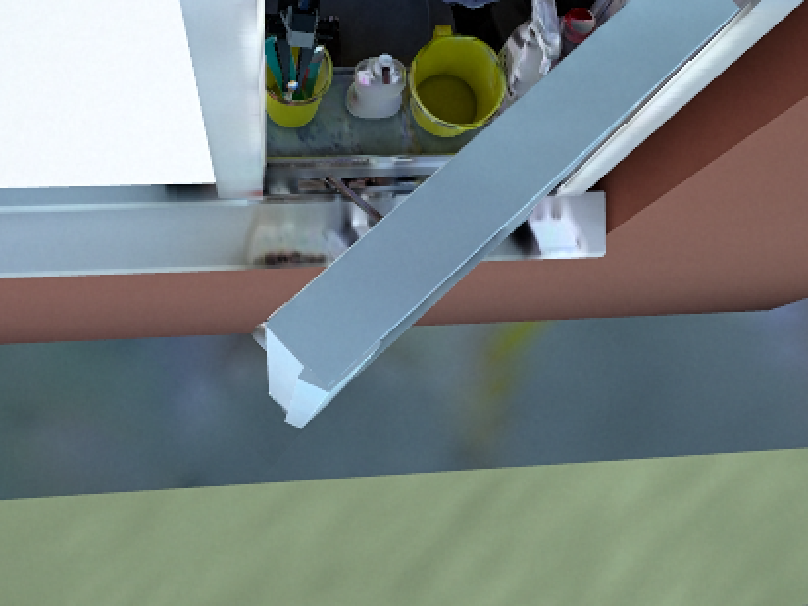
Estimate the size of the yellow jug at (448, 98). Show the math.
Actual size ≈ 16.3 cm
Edge pixels: (432, 133), (478, 39)
Apparent size = √((478 − 432)² + (133 − 39)²) = 105 px
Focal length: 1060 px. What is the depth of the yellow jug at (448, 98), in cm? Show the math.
Depth = focal length × actual size ÷ apparent size = 1060 × 16.3 ÷ 105 = 164.6 cm
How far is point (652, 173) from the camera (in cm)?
148.6
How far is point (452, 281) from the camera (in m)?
1.54
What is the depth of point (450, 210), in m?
0.82
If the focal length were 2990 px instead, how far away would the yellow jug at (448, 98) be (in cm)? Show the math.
Depth = focal length × actual size ÷ apparent size = 2990 × 16.3 ÷ 105 = 464.2 cm
